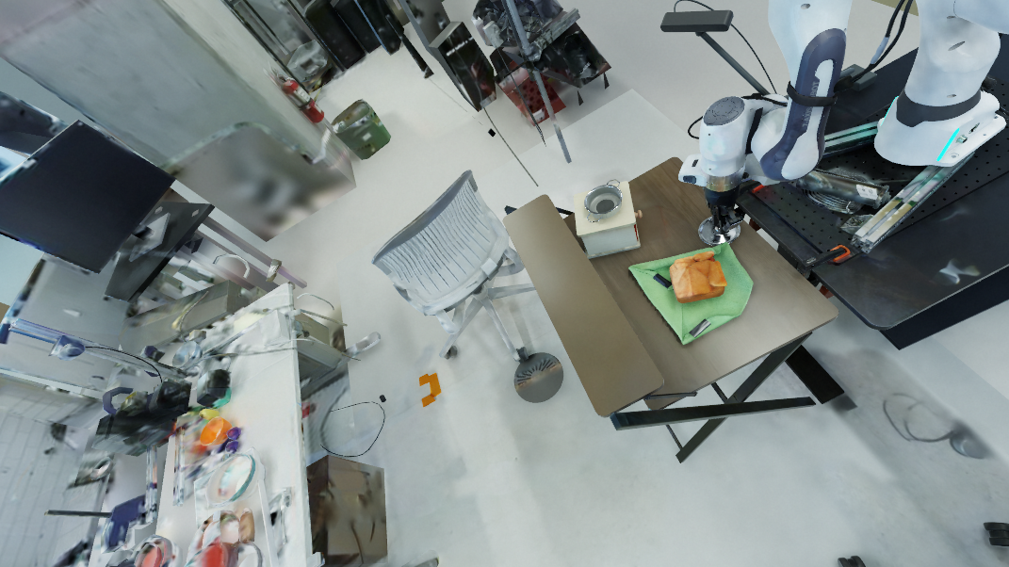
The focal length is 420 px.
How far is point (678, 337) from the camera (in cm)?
96.5
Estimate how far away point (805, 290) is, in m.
0.919
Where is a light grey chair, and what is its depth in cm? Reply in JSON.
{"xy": [459, 233], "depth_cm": 140.9}
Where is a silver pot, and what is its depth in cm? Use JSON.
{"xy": [608, 203], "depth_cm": 109.4}
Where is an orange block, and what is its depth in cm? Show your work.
Position in the image: (691, 270)
Endpoints: (672, 285), (722, 270)
Apparent span = sqrt((722 - 672)**2 + (285 - 270)**2) = 52 px
Actual span ~ 11.3 cm
Distance = focal length * actual span / apparent span = 420 * 11.3 / 52 = 91.3 cm
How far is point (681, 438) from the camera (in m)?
1.502
